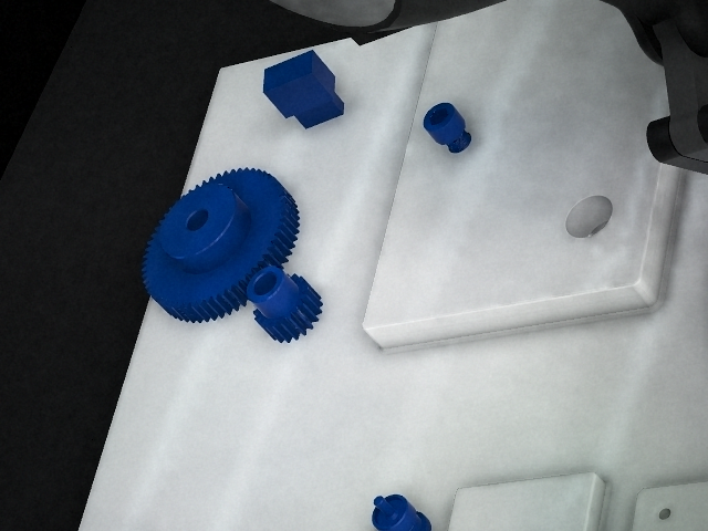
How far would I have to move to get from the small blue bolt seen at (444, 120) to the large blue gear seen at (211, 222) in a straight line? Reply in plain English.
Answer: About 10.0 cm.
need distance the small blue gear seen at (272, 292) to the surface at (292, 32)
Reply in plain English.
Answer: It's about 16.3 cm.
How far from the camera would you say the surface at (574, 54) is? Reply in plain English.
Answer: The depth is 89.5 cm.
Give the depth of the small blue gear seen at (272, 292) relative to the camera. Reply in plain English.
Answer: 89.4 cm from the camera.
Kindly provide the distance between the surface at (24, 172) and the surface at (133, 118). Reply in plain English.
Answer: The distance is about 5.4 cm.
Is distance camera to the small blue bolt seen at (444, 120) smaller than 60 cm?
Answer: no
